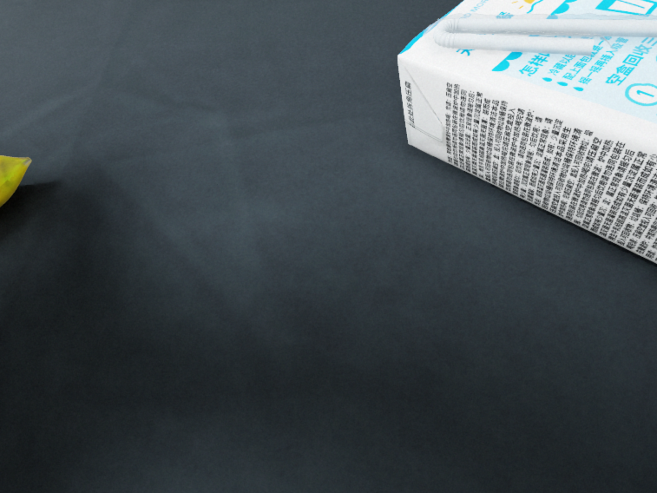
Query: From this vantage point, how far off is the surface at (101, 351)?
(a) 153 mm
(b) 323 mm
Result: (a)
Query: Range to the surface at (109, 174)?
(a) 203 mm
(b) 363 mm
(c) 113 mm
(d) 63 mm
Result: (a)
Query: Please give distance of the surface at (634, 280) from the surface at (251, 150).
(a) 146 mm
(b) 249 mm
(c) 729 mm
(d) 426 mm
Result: (a)
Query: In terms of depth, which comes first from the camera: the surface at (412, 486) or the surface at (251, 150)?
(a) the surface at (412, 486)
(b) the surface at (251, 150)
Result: (a)
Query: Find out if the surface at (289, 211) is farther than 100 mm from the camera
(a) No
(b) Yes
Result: (b)
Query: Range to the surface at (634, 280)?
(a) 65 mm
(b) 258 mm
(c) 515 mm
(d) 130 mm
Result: (d)
